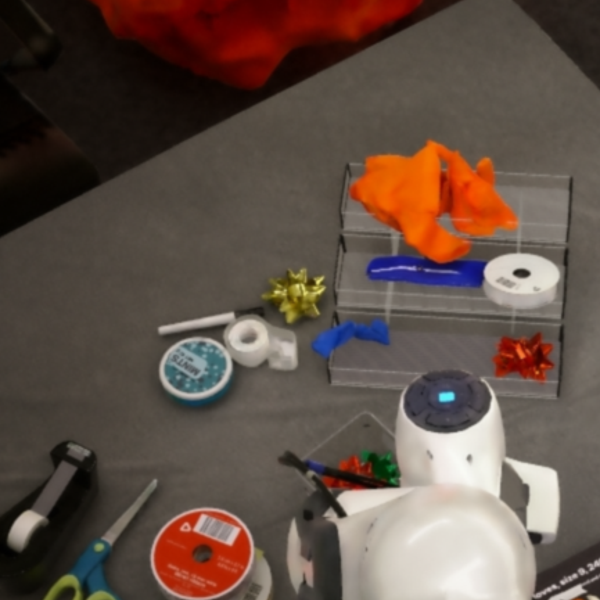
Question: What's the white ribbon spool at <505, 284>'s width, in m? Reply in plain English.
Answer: I'd put it at 0.08m.

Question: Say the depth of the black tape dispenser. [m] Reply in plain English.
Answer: Estimated at 1.71m.

